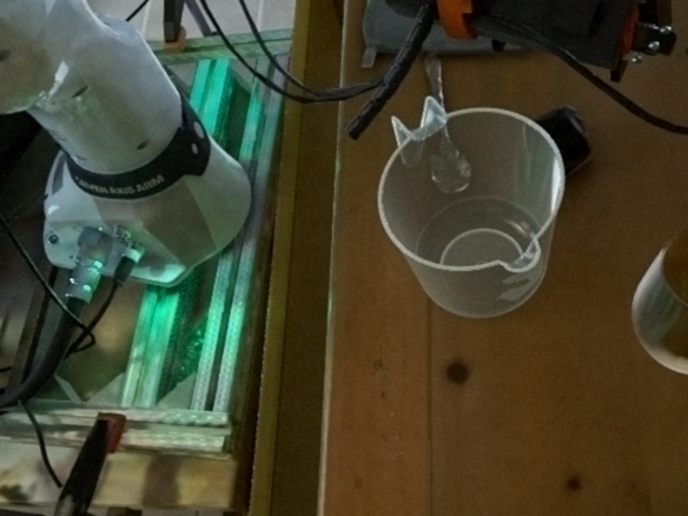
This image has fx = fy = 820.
Does the gap between the lens and pixel (626, 338) exceed 800 millimeters? No
Can you tell if pixel (45, 134) is closer to the camera than pixel (656, 93)? No
If I drew a straight line from the translucent plastic measuring jug at (456, 237) to pixel (596, 185), how long would it be? Taking depth into account, the translucent plastic measuring jug at (456, 237) and pixel (596, 185) are 132 millimeters apart.
